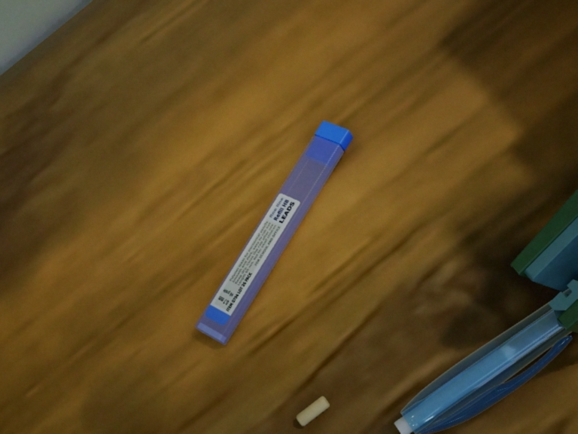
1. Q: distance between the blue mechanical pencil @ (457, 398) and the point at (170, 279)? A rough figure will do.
Close to 11 cm.
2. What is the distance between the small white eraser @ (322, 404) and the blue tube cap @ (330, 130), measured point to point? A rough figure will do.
approx 9 cm
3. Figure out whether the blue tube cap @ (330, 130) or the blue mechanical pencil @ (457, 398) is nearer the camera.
Going with the blue mechanical pencil.
